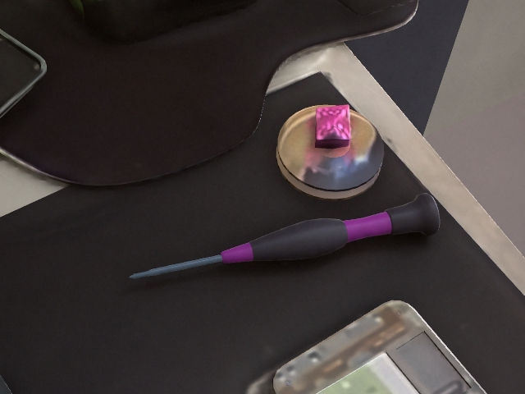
the round beige disc - width - 4.5 centimeters.
